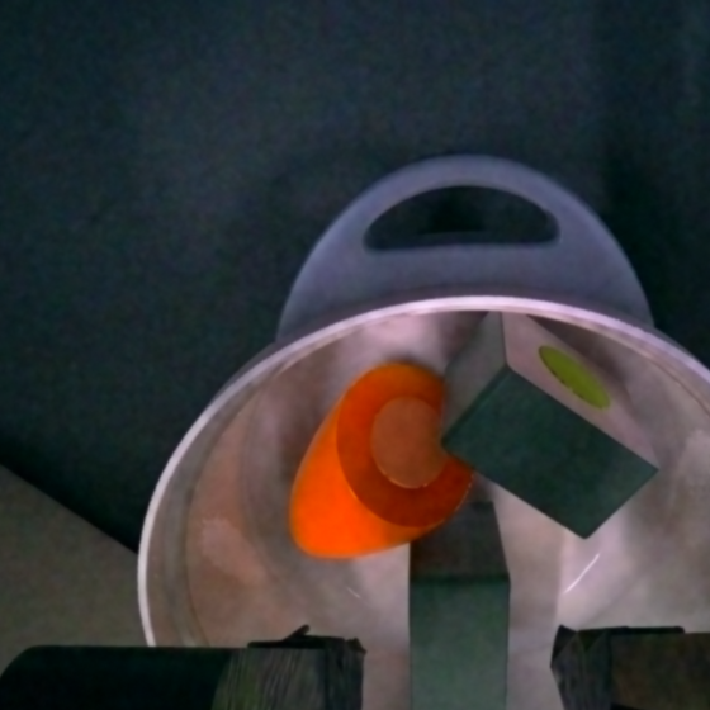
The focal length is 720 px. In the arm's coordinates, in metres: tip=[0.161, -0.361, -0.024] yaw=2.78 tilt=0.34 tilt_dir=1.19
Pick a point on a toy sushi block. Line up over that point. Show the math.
Toy sushi block: at (458, 581)
Spot straight below the gripper: (452, 617)
Offset right in the picture ≈ 0.001 m
Offset up in the picture ≈ 0.009 m
Picture right, in the arm's axes = (cos(yaw), sin(yaw)) = (cos(2.78), sin(2.78)) = (-0.935, 0.354)
Picture up, in the arm's axes = (-sin(yaw), cos(yaw)) = (-0.354, -0.935)
Move = offset right × picture right + offset up × picture up = 0.001 × (-0.935, 0.354) + 0.009 × (-0.354, -0.935) = (-0.004, -0.008) m
Target = tip + move = (0.161, -0.361) + (-0.004, -0.008) = (0.157, -0.369) m
Distance to move = √((-0.004)² + (-0.008)²) = 0.009 m
Lined up before the move (within 0.02 m)? 0.009 < 0.02, so yes
